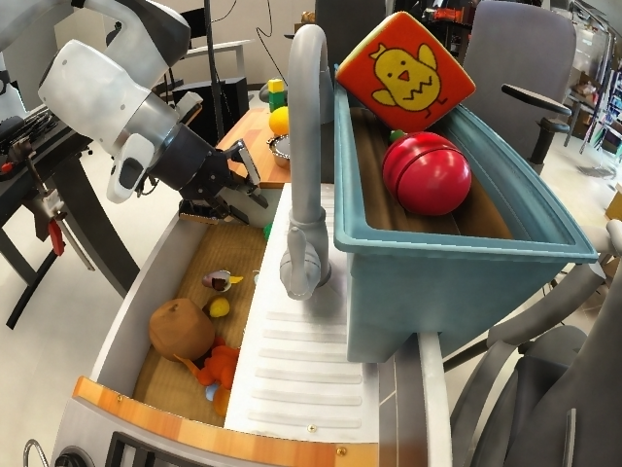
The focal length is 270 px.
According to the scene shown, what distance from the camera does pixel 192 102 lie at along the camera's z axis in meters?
0.310

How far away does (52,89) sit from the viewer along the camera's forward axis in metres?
0.147

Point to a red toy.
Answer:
(431,179)

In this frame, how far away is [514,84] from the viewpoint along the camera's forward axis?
1.910ft

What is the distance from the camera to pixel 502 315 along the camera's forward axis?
0.099 metres

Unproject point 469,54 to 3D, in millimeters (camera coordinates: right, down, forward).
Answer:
(588, -660, 714)

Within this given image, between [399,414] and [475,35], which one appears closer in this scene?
[399,414]

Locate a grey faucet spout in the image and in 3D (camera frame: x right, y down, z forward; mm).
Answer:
(302, 78), at (-5, -90, 138)

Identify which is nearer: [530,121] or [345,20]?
[345,20]

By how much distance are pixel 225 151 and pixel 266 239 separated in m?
0.161

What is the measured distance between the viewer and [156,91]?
51.0cm

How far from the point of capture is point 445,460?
6.9 centimetres

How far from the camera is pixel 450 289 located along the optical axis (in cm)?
8.4

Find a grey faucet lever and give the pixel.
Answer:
(300,258)

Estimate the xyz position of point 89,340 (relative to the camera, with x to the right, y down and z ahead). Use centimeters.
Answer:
(-85.0, 40.9, 72.5)

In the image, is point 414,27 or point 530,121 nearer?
point 414,27

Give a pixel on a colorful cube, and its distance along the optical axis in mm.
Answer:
(397,89), 167 mm

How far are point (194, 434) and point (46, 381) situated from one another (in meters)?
1.102

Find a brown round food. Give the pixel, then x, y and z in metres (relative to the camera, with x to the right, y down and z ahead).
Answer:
(173, 327), at (-0.153, 0.104, 0.259)

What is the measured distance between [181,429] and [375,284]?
19.5 centimetres

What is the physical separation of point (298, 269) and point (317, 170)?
69 millimetres

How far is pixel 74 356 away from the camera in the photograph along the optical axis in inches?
26.03
